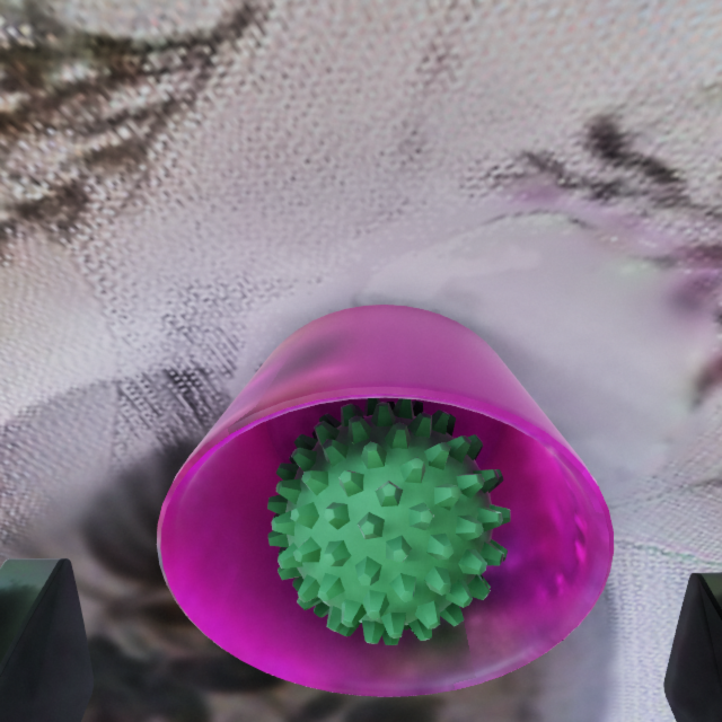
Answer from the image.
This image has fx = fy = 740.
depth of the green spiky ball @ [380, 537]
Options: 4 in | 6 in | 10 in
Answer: 4 in
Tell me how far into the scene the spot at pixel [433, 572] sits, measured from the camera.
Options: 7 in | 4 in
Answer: 4 in
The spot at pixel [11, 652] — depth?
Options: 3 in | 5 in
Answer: 3 in
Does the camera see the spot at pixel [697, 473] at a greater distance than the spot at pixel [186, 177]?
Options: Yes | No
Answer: Yes
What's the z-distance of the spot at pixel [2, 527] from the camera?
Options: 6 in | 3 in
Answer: 6 in
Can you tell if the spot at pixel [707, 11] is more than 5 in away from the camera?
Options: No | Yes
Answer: No
